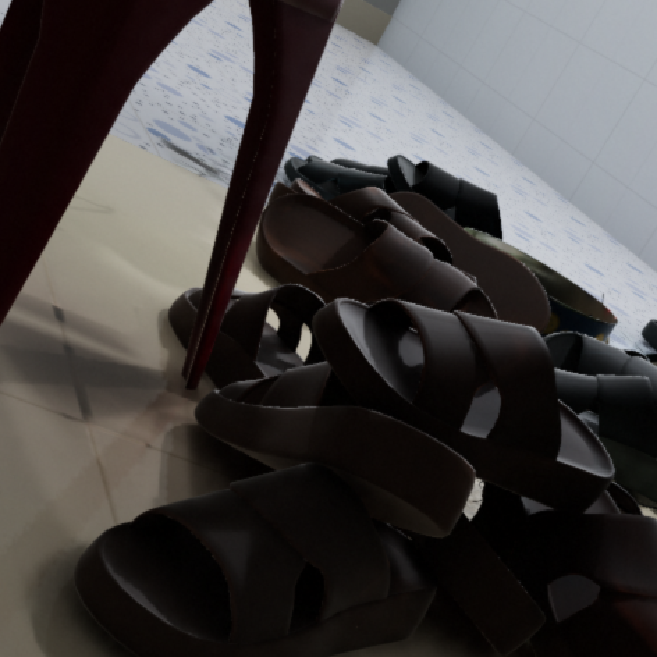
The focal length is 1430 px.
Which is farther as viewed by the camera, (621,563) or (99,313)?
(99,313)

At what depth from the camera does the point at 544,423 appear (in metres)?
0.872

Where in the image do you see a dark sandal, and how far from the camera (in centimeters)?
(287, 551), 72.0 centimeters

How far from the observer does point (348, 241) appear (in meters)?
1.454

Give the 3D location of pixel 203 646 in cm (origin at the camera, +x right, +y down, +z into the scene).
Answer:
(-5.8, 14.8, 66.9)

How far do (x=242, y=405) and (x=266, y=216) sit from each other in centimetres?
58.5

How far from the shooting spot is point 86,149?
0.795m

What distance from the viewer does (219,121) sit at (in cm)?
209.2

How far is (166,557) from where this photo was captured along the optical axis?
28.79 inches

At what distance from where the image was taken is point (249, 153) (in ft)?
3.327

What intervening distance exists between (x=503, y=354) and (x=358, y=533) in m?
0.157

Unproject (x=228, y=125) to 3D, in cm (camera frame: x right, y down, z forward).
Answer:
(-14.7, -29.8, 210.3)

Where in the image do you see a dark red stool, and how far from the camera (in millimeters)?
(107, 17), 769 millimeters

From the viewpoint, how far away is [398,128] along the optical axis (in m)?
3.237

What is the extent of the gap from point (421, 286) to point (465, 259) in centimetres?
28.7

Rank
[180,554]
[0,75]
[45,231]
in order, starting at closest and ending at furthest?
[180,554] → [45,231] → [0,75]

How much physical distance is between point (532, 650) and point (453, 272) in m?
0.539

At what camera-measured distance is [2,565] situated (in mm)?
689

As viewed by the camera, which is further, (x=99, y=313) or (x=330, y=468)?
(x=99, y=313)
